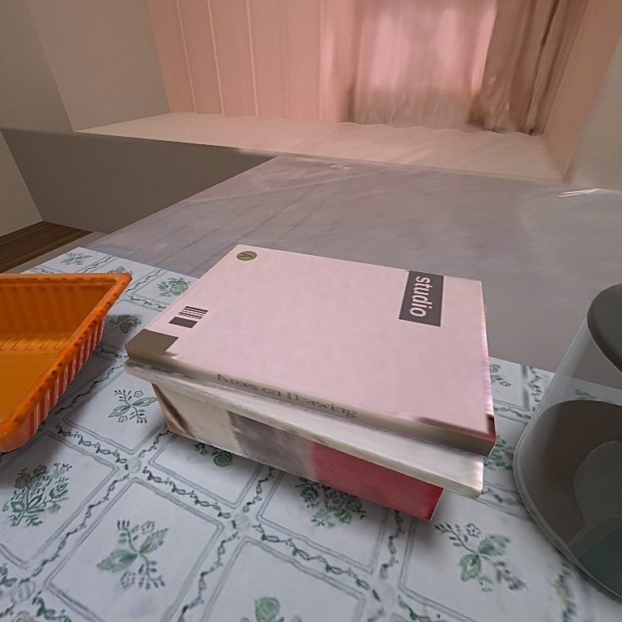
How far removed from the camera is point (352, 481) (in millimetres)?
248

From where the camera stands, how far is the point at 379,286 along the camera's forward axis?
0.986 ft

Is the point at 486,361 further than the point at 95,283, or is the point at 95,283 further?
the point at 95,283

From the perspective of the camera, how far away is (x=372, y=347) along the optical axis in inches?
9.41

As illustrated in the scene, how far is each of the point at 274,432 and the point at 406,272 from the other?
7.00 inches

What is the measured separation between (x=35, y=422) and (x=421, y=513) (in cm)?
30.7

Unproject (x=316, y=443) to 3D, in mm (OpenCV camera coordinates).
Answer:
(4, 88, 236)

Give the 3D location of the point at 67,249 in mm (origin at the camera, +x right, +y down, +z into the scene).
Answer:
(-1104, -277, 1613)

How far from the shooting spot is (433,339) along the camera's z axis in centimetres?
24.5

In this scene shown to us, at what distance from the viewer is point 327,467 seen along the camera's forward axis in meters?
0.249

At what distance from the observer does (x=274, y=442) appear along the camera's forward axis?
254mm

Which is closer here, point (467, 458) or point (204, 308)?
point (467, 458)

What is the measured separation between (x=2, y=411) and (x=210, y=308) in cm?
22.3

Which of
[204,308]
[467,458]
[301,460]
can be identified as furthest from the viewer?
[204,308]

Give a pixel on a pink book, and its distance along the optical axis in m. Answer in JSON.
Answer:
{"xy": [394, 371], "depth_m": 0.221}

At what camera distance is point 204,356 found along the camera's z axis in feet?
0.762

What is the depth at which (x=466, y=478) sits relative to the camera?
181mm

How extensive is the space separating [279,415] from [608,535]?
19.0 cm
